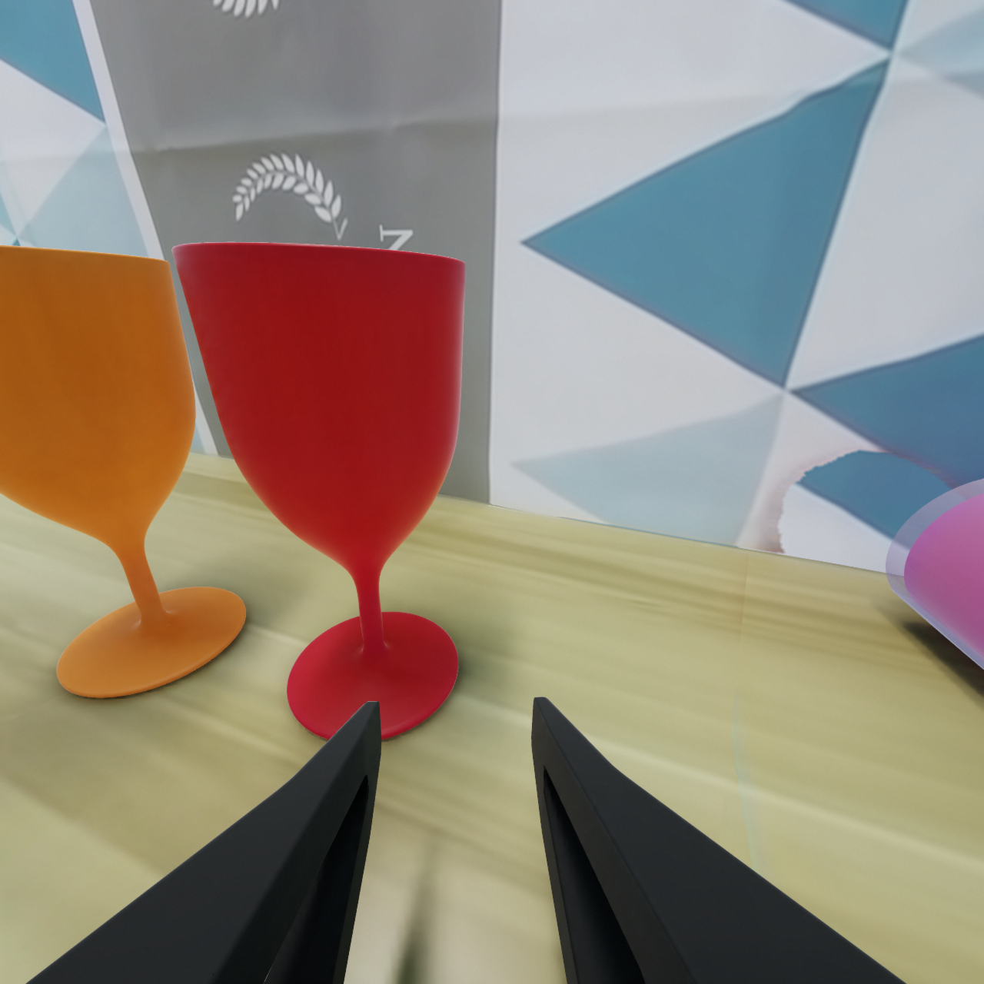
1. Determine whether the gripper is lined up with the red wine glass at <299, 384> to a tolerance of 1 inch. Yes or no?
no
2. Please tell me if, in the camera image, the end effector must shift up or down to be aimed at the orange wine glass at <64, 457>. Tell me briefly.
Up, as the camera sees it.
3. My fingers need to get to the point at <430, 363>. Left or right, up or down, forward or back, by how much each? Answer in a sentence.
That's 0.2 inches left, 3.2 inches up and 1.8 inches forward.
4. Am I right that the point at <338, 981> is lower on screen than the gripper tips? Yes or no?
Yes.
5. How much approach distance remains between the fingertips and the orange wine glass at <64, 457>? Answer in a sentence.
It's 2.7 inches.
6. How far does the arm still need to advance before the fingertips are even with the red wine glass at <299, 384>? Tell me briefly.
About 1.2 inches.
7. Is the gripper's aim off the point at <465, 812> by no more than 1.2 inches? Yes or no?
no
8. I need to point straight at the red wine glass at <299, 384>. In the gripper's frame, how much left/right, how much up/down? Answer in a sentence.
Aligning the claw with the red wine glass at <299, 384> in the end effector's frame takes 1.5 inches left and 3.0 inches up.
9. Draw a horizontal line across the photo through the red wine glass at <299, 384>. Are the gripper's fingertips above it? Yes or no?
No.
